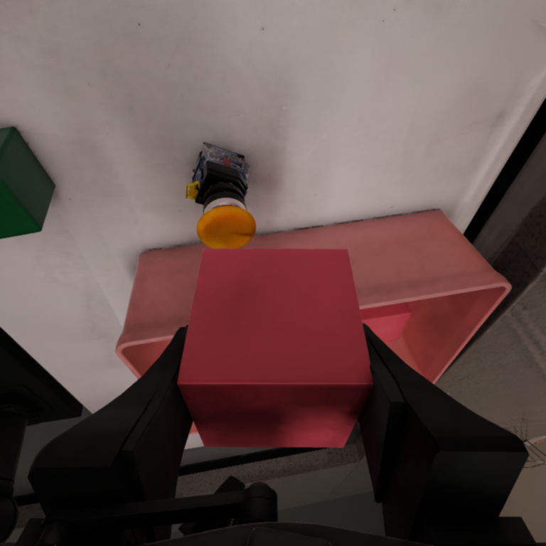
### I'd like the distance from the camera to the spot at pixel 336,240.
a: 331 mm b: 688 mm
a: 331 mm

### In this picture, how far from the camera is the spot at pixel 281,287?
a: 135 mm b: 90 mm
a: 135 mm

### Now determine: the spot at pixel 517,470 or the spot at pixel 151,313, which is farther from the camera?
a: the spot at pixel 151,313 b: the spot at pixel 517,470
a: the spot at pixel 151,313

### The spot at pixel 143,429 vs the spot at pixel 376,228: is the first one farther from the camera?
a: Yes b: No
b: No

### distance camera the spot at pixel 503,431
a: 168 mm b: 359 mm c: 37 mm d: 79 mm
d: 79 mm

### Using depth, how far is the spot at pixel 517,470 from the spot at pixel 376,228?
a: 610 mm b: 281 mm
b: 281 mm

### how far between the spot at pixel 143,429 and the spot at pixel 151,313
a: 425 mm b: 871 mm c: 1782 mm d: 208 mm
d: 208 mm

